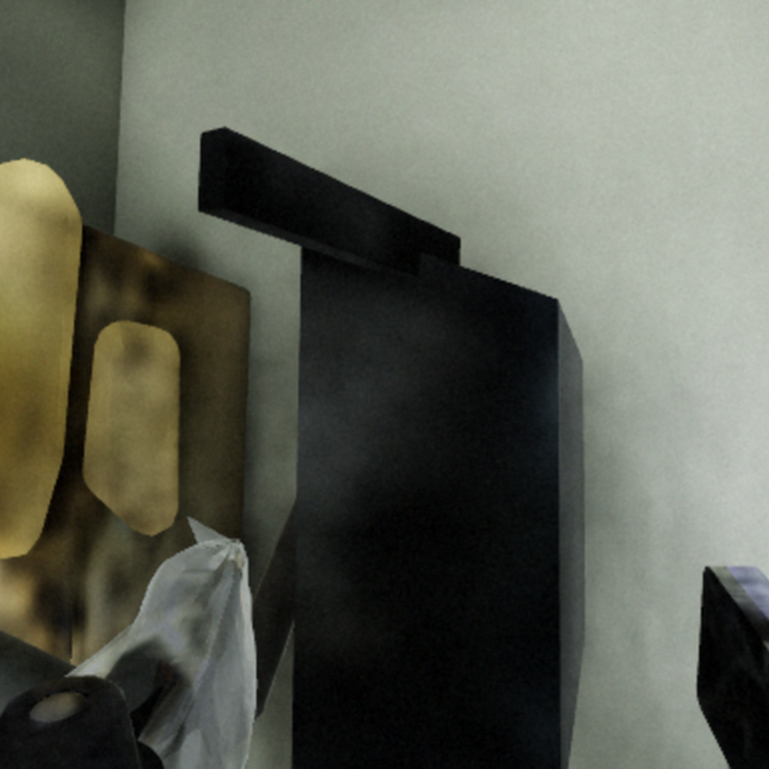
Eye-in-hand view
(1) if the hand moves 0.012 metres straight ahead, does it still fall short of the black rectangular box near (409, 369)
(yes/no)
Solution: Yes.
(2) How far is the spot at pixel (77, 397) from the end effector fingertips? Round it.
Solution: About 0.14 metres.
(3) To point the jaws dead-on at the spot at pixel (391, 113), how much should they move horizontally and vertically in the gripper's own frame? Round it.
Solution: Adjust 0.03 metres left and 0.09 metres up.
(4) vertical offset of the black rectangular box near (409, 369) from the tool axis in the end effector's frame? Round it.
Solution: Move 0.03 metres up.
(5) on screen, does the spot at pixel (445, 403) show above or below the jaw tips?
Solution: The spot at pixel (445, 403) appears above the jaw tips in the picture.
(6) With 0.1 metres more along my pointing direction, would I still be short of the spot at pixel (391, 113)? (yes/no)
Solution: Yes.
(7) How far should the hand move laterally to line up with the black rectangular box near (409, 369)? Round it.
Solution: Roughly 0.01 metres left for the black rectangular box near (409, 369).
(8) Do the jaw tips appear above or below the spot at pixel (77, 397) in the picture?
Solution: In the picture, the jaw tips are below the spot at pixel (77, 397).
